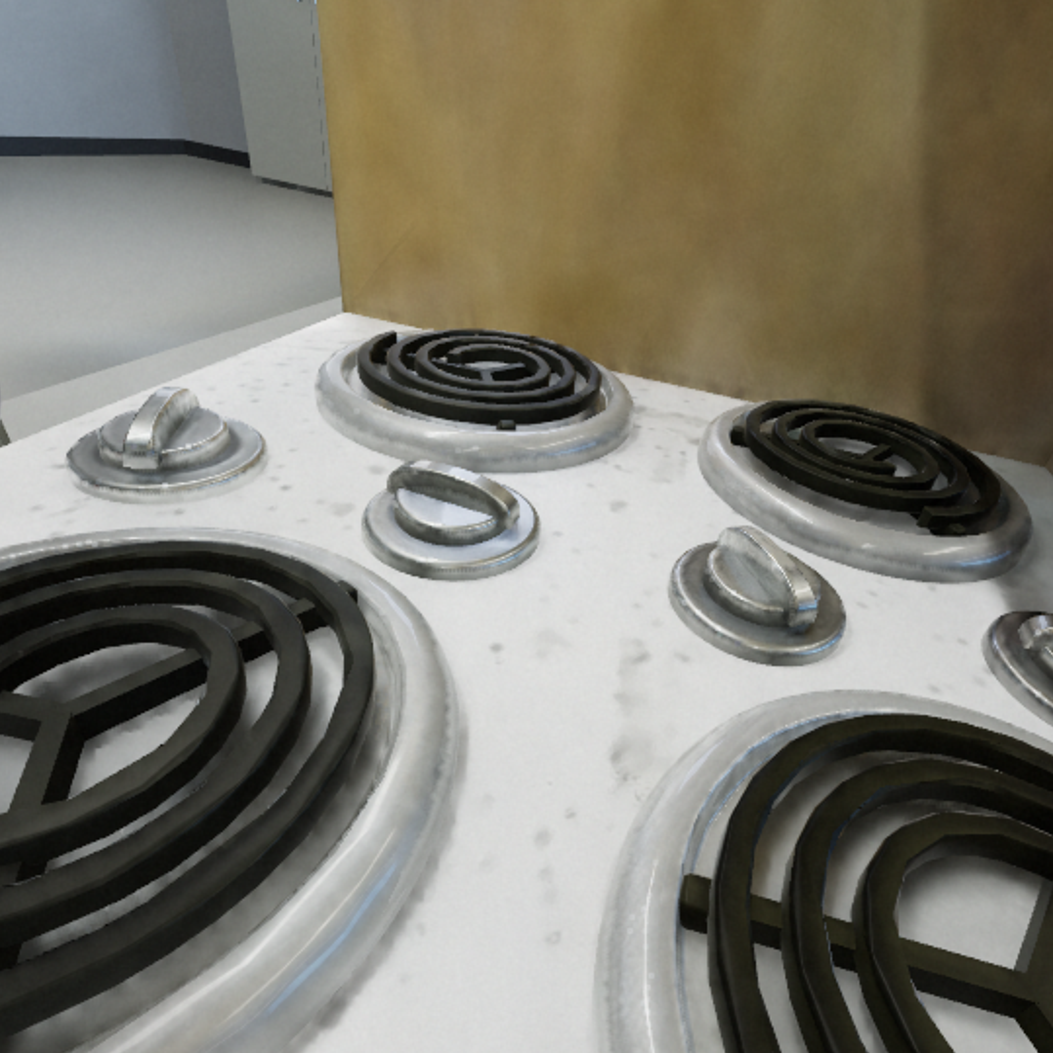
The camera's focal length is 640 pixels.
### Looking at the hob knob at pixel <764, 598>, how wide is it? Give it in centimeters. Answer in JSON.
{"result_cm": 2.3}

### Let me know whether the stove knob at pixel <176, 442> exceeds 1.1 centimeters in width. Answer in JSON.
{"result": true}

### Okay, and how long is the hob knob at pixel <764, 598>? Give it in centimeters. Answer in JSON.
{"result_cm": 3.4}

### Can you tell how far the stove knob at pixel <176, 442> is from the camera? Give it in centimeters. Answer in JSON.
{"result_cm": 19.5}

### how long the stove knob at pixel <176, 442> in real life
Give it in centimeters. Answer in JSON.
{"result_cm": 3.5}

